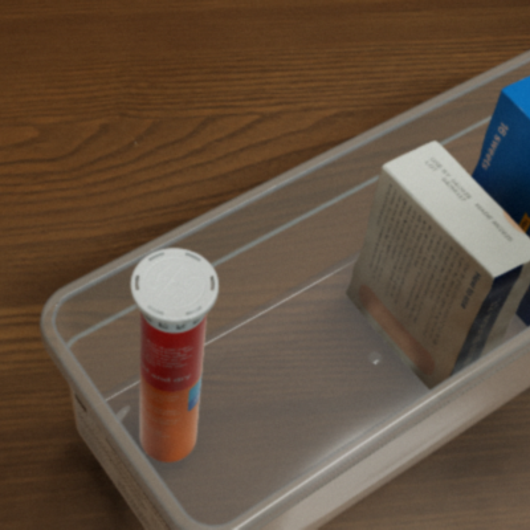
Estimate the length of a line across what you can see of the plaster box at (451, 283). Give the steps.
Physical size ≈ 9.5 cm
Edge pixels: (373, 200), (503, 339)
Size in the image = sqrt((503 - 373)^2 + (339 - 200)^2) = 190 px
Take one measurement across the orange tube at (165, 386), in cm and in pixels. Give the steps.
Physical size ≈ 2.6 cm
Edge pixels: (140, 386), (200, 386)
Size in the image = 200 - 140 = 60 px
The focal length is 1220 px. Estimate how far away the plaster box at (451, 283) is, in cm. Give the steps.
Depth = focal length * physical size / size in the image = 1220 * 9.5 / 190 = 61.0 cm
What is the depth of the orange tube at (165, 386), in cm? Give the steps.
Depth = focal length * physical size / size in the image = 1220 * 2.6 / 60 = 52.9 cm
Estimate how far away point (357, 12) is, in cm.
77.9
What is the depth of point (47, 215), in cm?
66.2
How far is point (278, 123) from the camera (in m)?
0.72
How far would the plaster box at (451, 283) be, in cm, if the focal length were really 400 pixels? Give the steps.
Depth = focal length * physical size / size in the image = 400 * 9.5 / 190 = 20.0 cm
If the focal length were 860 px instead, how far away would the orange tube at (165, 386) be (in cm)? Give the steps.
Depth = focal length * physical size / size in the image = 860 * 2.6 / 60 = 37.3 cm
